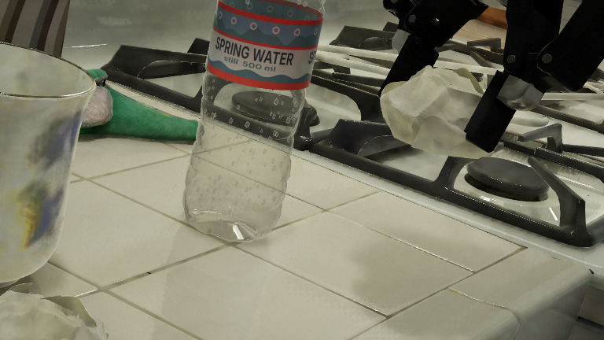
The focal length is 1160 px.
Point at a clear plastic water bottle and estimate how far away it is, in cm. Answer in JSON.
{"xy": [257, 164], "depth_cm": 65.5}
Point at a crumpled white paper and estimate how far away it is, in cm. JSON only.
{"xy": [431, 128], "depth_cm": 56.4}
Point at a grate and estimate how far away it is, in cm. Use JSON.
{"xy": [123, 72], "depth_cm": 102.3}
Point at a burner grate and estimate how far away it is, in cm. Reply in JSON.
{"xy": [572, 223], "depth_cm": 82.6}
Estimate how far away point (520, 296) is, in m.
0.687
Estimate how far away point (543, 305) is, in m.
0.690
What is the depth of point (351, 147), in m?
0.922
